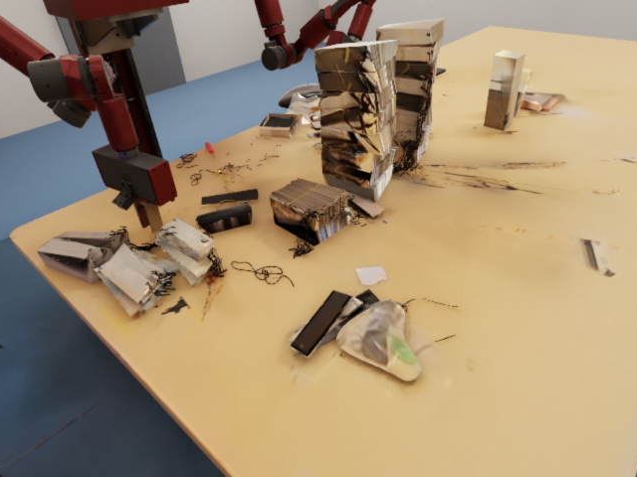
- I'd like to know which is nearer the camera: the black tag at (315, 327) or the spot at pixel (586, 160).
= black tag at (315, 327)
- I'd like to know which is nearer the camera: the spot at pixel (592, 356) or the spot at pixel (537, 150).
= spot at pixel (592, 356)
- I'd like to know which is nearer the camera: the spot at pixel (445, 185) or the spot at pixel (573, 51).
= spot at pixel (445, 185)
- I'd like to know which is nearer the camera: the spot at pixel (489, 208) or the spot at pixel (230, 313).
= spot at pixel (230, 313)
